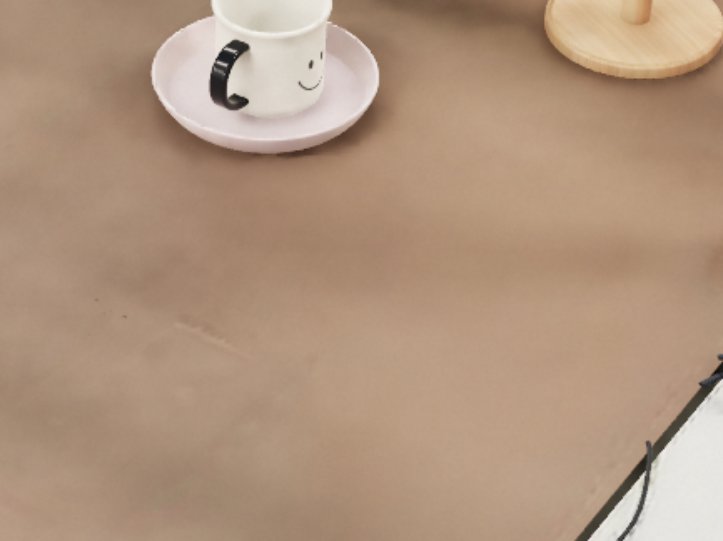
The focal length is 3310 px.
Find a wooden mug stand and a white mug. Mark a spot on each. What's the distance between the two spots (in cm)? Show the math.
Wooden mug stand: at (620, 35), depth: about 273.4 cm
White mug: at (276, 74), depth: about 261.7 cm
Offset across the image: about 28.9 cm
Depth offset = 273.4 - 261.7 = 11.7 cm
Total distance = sqrt(offset across the image^2 + depth offset^2) = sqrt(28.9^2 + 11.7^2) = 31.2 cm
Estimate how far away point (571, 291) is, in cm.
248.5
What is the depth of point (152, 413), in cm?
236.7
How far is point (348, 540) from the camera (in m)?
2.264
